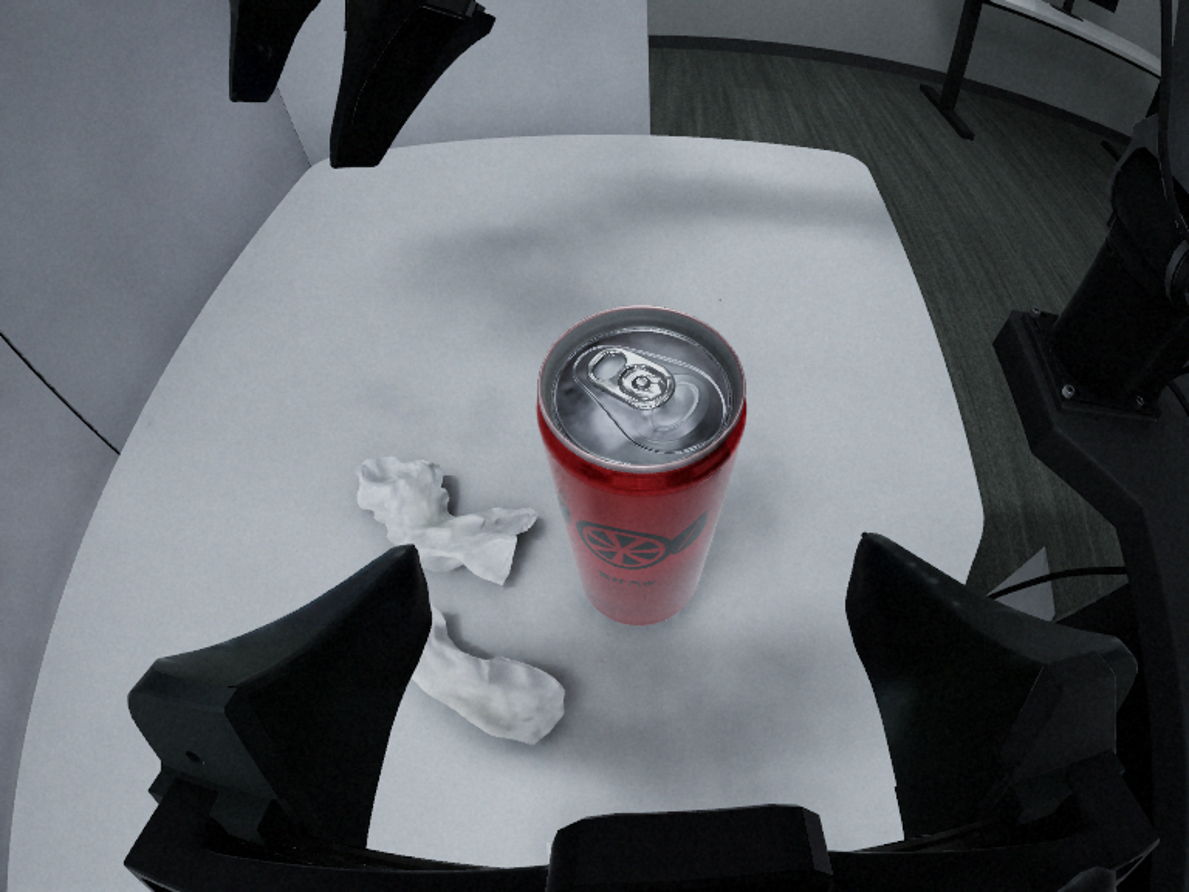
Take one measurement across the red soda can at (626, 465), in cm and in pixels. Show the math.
True size ≈ 4.9 cm
Opposite edges: (548, 465), (733, 465)
Size in pixels = 733 − 548 = 185 px
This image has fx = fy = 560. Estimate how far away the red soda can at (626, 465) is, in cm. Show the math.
Depth = focal length × true size / size in pixels = 560 × 4.9 / 185 = 14.8 cm
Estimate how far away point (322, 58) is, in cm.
42.8
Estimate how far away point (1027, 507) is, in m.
1.030
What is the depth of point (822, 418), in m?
0.306
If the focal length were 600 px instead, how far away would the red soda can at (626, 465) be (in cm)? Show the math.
Depth = focal length × true size / size in pixels = 600 × 4.9 / 185 = 15.9 cm
